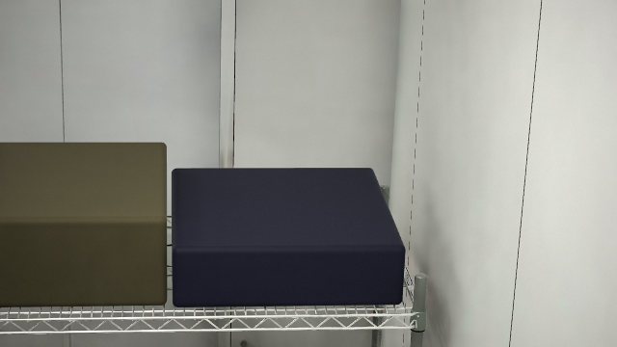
<question>How far into the scene is the navy bin @ column 218, row 213, counting from the camera?</question>
<answer>about 2.87 metres</answer>
<question>Give the depth of the surface at column 605, row 189 relative to the camera.</question>
<answer>about 1.74 metres</answer>
<question>Tell me the distance from the viewpoint to the surface at column 179, row 27.</question>
<answer>about 3.66 metres</answer>
<question>Need depth of the surface at column 2, row 151 from the camera.</question>
<answer>about 3.01 metres</answer>
<question>Estimate the depth separation of the surface at column 356, row 55 relative to the surface at column 258, row 253.</question>
<answer>about 0.98 metres</answer>
